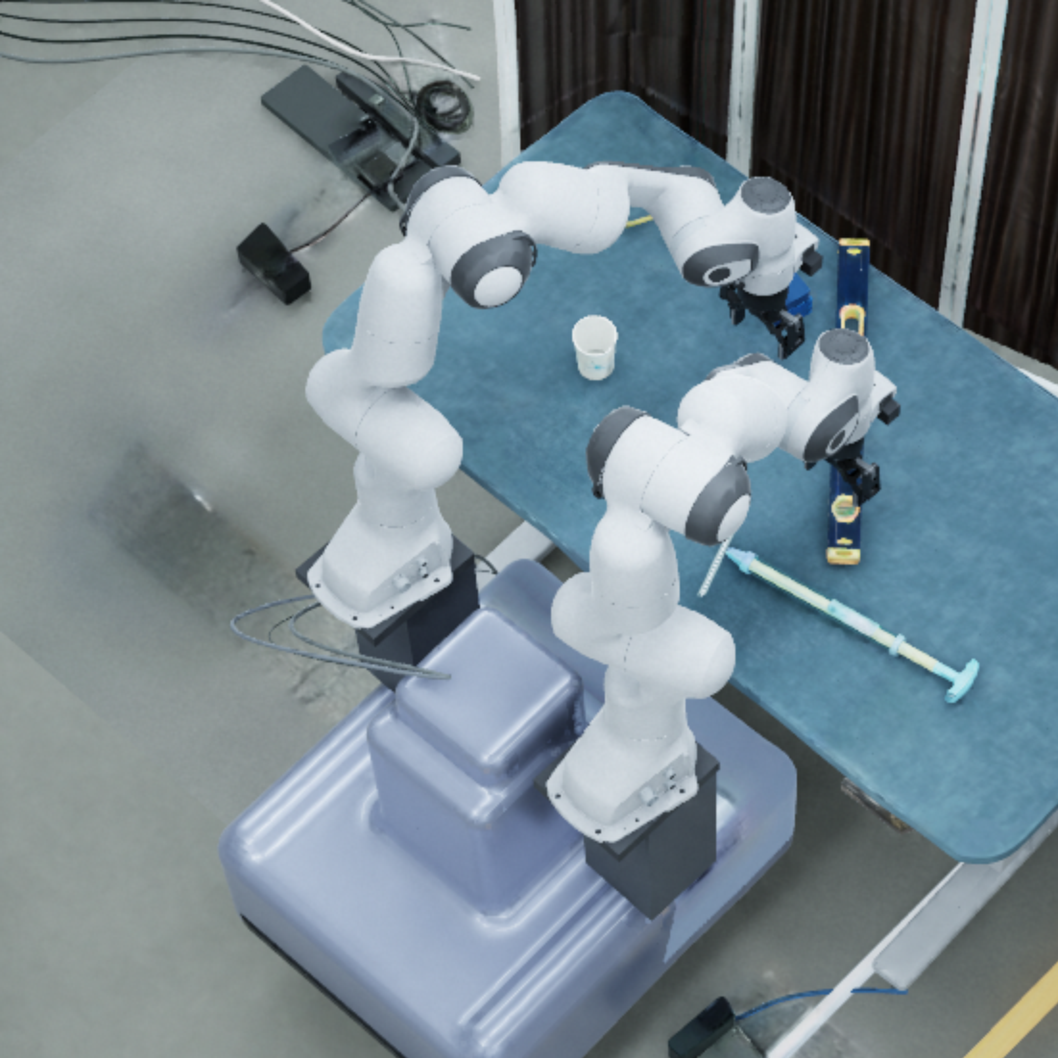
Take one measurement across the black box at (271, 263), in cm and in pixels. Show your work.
Actual size ≈ 15.8 cm
Edges: (245, 237), (303, 294)
Apparent size = √((303 - 245)² + (294 - 237)²) = 81 px
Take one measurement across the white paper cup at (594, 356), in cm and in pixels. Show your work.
Actual size ≈ 9.9 cm
Edges: (594, 314), (594, 379)
Apparent size = 379 - 314 = 65 px
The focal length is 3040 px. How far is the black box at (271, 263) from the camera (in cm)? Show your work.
Depth = focal length · actual size / apparent size = 3040 · 15.8 / 81 = 593.0 cm
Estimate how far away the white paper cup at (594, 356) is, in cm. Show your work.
Depth = focal length · actual size / apparent size = 3040 · 9.9 / 65 = 463.0 cm
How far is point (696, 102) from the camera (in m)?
5.285
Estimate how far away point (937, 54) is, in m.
4.805
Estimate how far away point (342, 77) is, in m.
5.888
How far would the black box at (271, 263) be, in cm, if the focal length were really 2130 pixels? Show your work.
Depth = focal length · actual size / apparent size = 2130 · 15.8 / 81 = 415.5 cm
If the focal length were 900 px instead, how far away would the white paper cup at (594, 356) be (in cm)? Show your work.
Depth = focal length · actual size / apparent size = 900 · 9.9 / 65 = 137.1 cm
